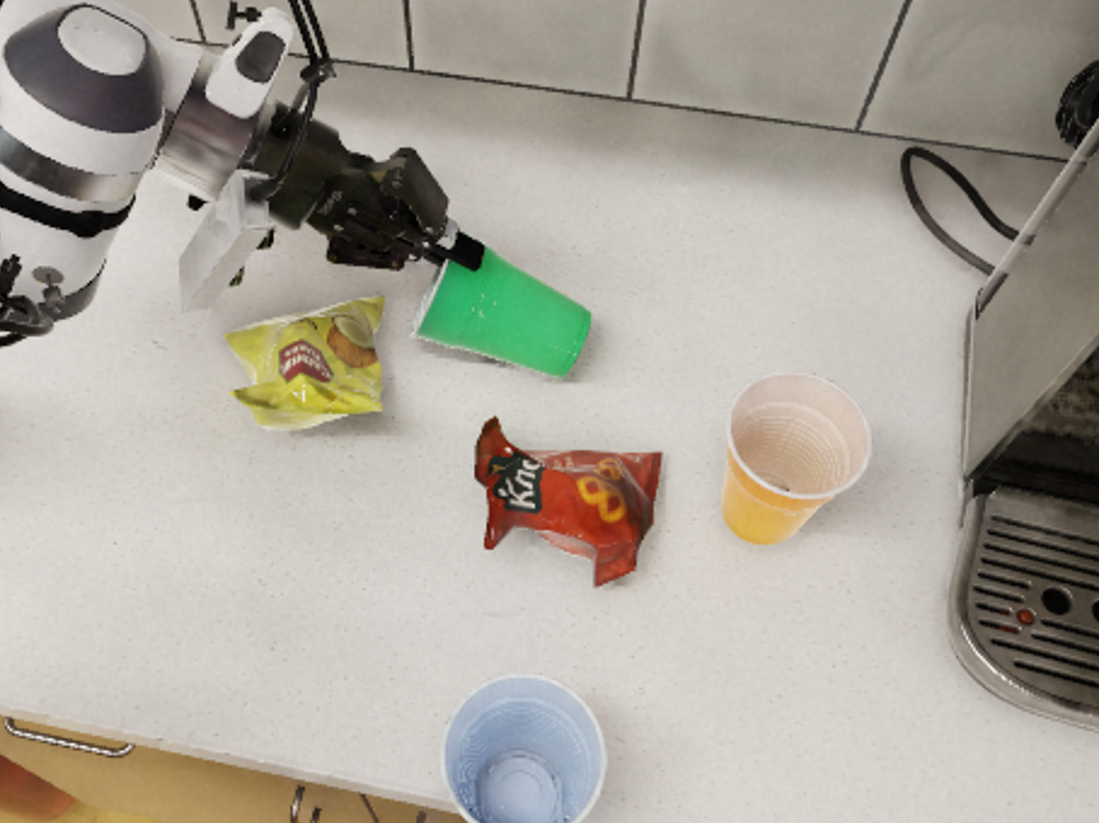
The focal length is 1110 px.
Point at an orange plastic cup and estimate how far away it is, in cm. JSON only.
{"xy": [783, 451], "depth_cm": 79.0}
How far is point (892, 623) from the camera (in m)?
0.764
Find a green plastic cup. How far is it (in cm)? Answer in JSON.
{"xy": [492, 327], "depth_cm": 80.8}
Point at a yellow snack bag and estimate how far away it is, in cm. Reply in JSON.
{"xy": [323, 366], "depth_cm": 80.4}
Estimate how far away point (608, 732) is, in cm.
73.2
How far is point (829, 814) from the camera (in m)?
0.704
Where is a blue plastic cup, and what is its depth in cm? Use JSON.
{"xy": [536, 766], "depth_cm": 72.1}
